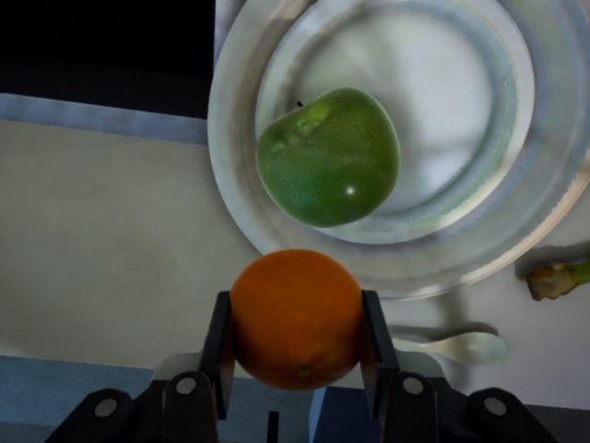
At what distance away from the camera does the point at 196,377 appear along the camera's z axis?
0.102m

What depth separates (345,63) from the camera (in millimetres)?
215

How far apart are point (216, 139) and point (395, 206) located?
12.1 centimetres

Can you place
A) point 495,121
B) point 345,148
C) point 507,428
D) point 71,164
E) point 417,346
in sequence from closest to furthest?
point 507,428, point 345,148, point 495,121, point 71,164, point 417,346

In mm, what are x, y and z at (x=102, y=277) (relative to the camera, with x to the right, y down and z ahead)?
(-142, 41, 290)

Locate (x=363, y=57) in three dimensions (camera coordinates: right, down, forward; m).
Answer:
(0.037, -0.089, 0.214)

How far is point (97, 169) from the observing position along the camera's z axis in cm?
25.0

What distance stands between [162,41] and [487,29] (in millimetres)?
839

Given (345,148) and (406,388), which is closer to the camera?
(406,388)

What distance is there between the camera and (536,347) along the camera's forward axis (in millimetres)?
318

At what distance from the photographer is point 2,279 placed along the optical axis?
291 millimetres

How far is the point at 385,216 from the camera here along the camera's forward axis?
25.7 centimetres

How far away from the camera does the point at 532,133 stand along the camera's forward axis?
23.5 cm

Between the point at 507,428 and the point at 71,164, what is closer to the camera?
the point at 507,428

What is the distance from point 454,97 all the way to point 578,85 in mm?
62

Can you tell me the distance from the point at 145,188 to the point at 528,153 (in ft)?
0.794

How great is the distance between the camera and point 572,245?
0.273 m
